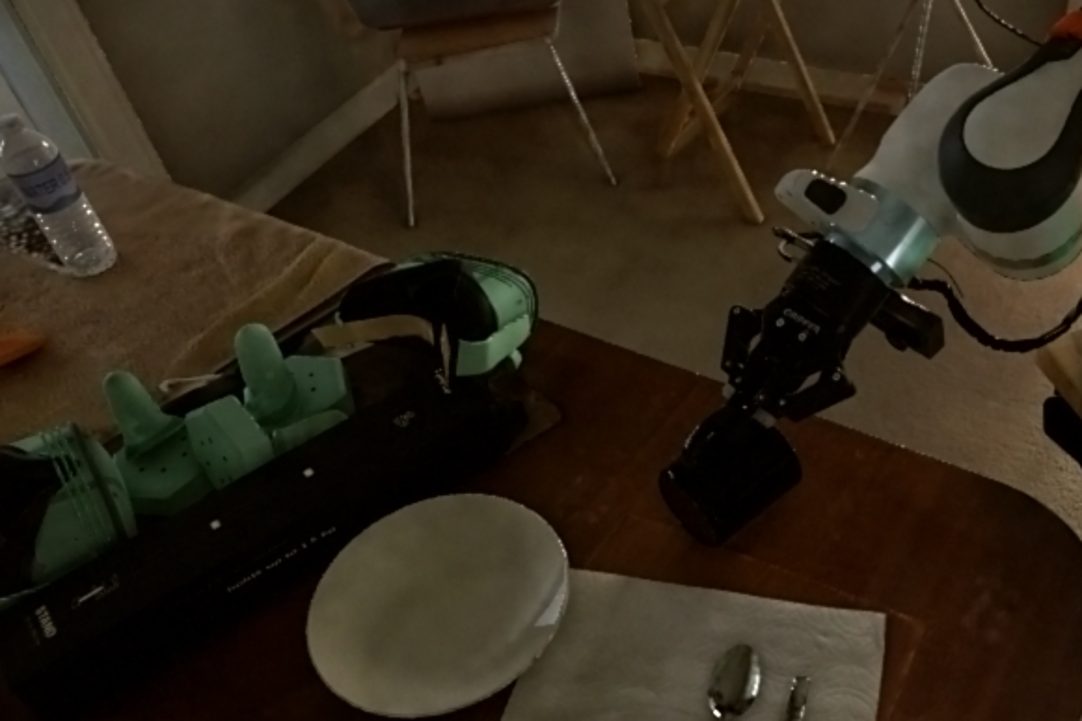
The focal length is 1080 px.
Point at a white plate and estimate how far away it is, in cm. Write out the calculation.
Position in the image: (410, 595)
Opposite edges: (314, 667), (561, 544)
Span in the image = √((561 − 314)² + (667 − 544)²) = 276 px
Actual span ≈ 21.9 cm
Distance from the camera = focal length × actual span ÷ span in the image = 1080 × 21.9 ÷ 276 = 85.7 cm
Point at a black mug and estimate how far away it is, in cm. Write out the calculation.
Position in the image: (730, 490)
Opposite edges: (674, 514), (778, 430)
Span in the image = √((778 − 674)² + (514 − 430)²) = 134 px
Actual span ≈ 11.8 cm
Distance from the camera = focal length × actual span ÷ span in the image = 1080 × 11.8 ÷ 134 = 95.1 cm
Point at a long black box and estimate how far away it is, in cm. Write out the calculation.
Position in the image: (190, 563)
Opposite edges: (241, 477), (299, 575)
Span in the image = √((299 − 241)² + (575 − 477)²) = 114 px
Actual span ≈ 10.2 cm
Distance from the camera = focal length × actual span ÷ span in the image = 1080 × 10.2 ÷ 114 = 96.6 cm
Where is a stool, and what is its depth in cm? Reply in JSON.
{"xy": [509, 34], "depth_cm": 253.6}
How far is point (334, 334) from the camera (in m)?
1.043
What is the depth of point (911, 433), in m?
2.057
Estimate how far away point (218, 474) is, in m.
1.014
